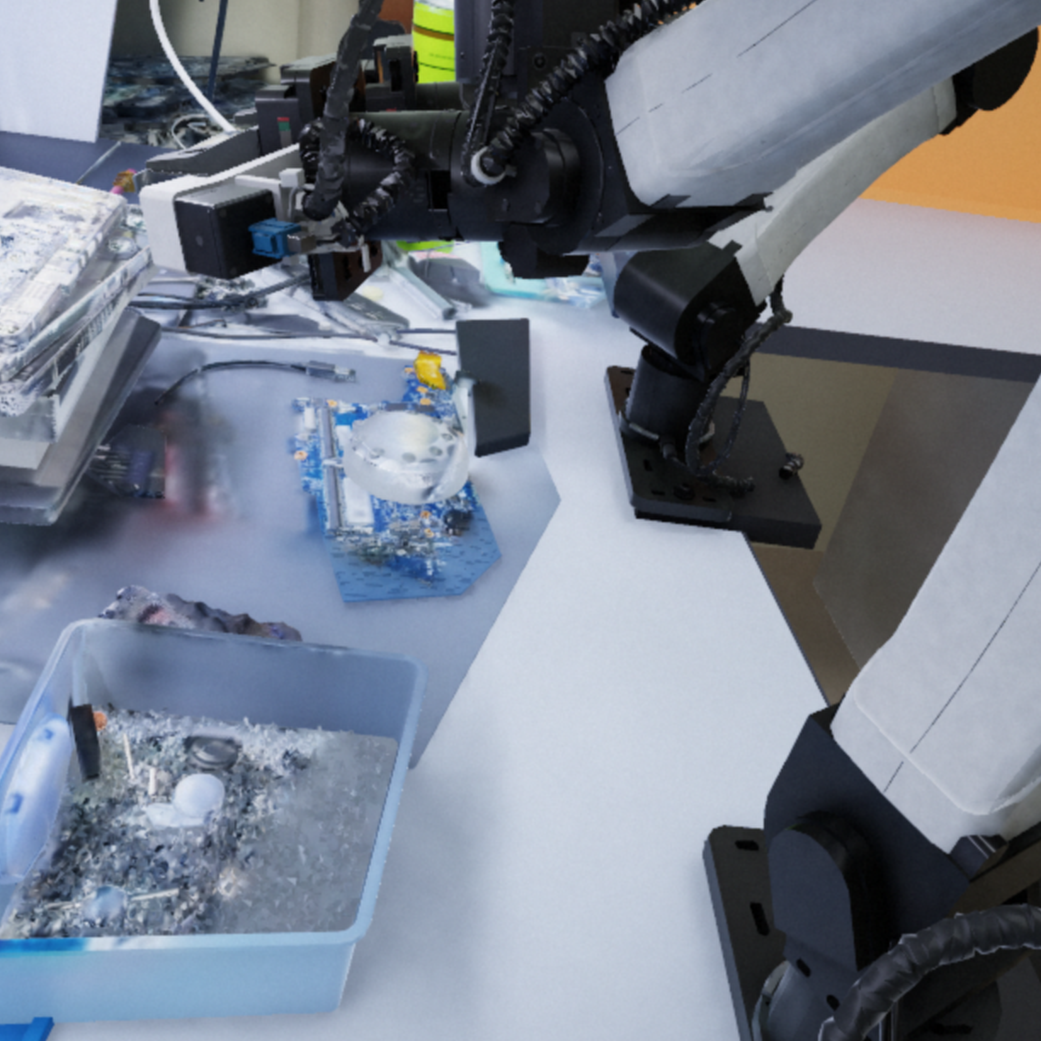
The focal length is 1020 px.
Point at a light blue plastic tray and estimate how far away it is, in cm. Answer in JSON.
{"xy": [2, 980], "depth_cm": 33.5}
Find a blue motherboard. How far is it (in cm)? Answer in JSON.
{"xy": [439, 562], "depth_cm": 60.4}
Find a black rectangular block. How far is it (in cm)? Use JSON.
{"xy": [497, 426], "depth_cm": 74.1}
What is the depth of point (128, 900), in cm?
38.3
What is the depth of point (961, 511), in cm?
152.6
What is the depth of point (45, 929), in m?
0.374
